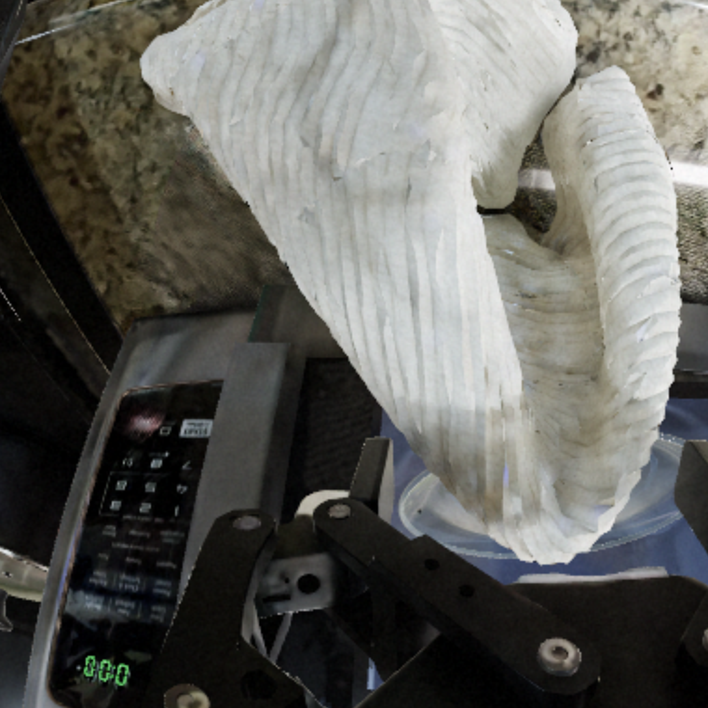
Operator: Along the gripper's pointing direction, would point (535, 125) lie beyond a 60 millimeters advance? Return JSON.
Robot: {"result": true}
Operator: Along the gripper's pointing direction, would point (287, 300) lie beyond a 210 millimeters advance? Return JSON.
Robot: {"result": false}
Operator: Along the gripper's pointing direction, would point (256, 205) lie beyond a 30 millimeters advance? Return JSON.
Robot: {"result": false}
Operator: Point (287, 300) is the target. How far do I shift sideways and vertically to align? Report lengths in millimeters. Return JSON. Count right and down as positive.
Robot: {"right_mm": -109, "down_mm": -23}
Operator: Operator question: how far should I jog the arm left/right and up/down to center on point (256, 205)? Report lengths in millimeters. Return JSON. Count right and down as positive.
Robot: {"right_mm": -85, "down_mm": -75}
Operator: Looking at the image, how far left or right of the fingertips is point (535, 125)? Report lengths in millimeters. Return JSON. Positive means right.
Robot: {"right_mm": 15}
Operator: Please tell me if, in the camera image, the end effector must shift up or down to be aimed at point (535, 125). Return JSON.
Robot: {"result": "up"}
